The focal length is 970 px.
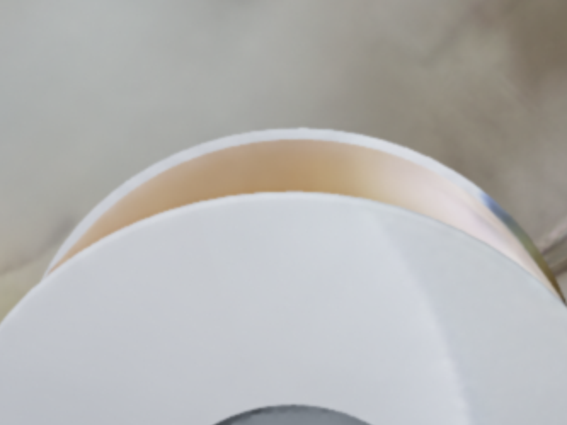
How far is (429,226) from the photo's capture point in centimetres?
8.5

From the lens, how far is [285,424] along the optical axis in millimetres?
93

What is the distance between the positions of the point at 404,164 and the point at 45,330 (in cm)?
4.2

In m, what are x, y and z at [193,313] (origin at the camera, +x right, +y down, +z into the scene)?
(-0.008, 0.009, 0.089)

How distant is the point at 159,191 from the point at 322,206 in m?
0.021

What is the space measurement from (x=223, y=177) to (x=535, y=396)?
36 mm

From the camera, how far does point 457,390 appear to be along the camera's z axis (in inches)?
3.55

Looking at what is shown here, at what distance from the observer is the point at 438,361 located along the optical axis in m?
0.089

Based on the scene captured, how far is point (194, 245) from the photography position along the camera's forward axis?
0.087m

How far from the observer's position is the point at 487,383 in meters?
0.090

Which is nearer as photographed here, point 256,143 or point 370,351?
point 370,351

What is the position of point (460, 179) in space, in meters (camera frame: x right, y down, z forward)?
(0.020, -0.004, 0.111)

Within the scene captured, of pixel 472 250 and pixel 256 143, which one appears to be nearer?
pixel 472 250

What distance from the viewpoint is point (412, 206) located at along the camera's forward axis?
0.299ft

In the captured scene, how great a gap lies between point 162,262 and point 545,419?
38mm

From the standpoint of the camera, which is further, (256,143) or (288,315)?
(256,143)

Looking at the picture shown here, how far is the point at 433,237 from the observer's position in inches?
3.37

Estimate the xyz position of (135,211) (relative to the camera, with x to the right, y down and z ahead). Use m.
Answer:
(-0.014, 0.000, 0.096)

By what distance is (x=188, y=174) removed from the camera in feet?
0.335
